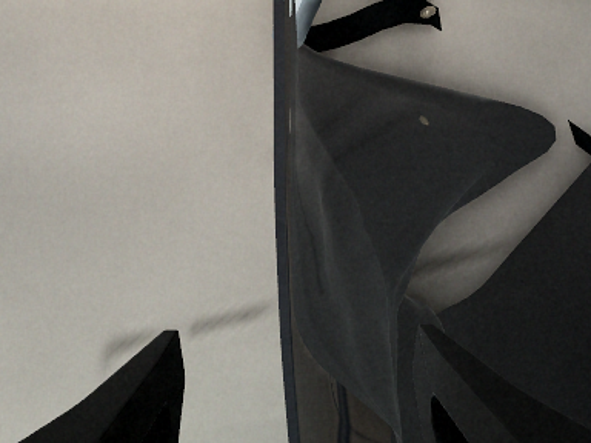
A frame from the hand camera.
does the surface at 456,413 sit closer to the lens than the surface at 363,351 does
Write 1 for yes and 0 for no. 1
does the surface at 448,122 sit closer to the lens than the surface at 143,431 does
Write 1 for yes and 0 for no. 0
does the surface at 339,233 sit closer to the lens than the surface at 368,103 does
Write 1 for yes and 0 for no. 1
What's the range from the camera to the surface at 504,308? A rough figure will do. The camera is 35 centimeters from the surface at 504,308.
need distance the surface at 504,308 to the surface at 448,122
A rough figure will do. About 13 centimeters apart.
